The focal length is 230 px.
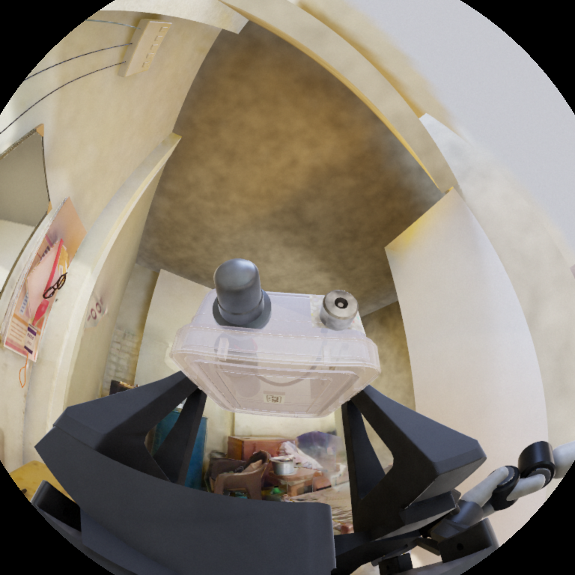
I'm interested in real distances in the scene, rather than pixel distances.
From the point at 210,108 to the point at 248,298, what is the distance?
1.961 meters

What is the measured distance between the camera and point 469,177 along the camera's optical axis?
34.43 inches

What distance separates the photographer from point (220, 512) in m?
0.026

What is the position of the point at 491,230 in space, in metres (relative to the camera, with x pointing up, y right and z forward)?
(0.258, 0.920, 0.733)

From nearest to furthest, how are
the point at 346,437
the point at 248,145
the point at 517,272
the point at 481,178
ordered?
the point at 346,437, the point at 517,272, the point at 481,178, the point at 248,145

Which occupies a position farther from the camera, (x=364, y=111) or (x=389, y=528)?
(x=364, y=111)

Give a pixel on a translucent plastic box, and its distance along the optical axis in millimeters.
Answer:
(248, 373), 73 millimeters

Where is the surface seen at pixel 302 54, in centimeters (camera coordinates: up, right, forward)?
(157.2, 10.3, 98.7)

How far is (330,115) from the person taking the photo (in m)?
1.395

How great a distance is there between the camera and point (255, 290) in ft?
0.207

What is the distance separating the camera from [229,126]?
58.44 inches

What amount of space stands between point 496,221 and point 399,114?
0.640 meters

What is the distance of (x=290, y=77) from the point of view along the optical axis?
45.18 inches

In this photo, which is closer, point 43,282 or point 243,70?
point 43,282

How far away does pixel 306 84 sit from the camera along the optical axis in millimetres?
1194

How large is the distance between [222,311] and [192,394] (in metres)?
0.058

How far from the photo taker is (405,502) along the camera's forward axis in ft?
0.121

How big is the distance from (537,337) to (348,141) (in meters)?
1.802
